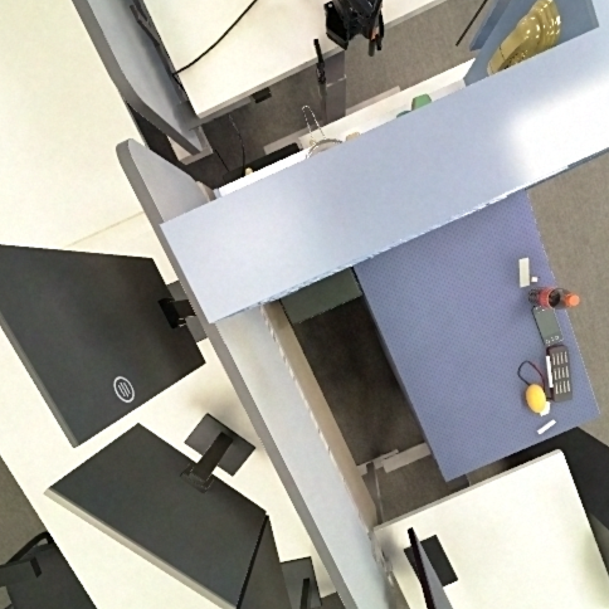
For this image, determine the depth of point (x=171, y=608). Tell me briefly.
Close to 4.6 feet.
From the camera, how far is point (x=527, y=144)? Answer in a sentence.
It's about 1.4 feet away.
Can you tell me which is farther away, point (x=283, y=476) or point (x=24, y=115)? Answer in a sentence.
Point (x=24, y=115) is further.
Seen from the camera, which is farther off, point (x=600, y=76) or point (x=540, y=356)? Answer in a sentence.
Point (x=540, y=356) is deeper.
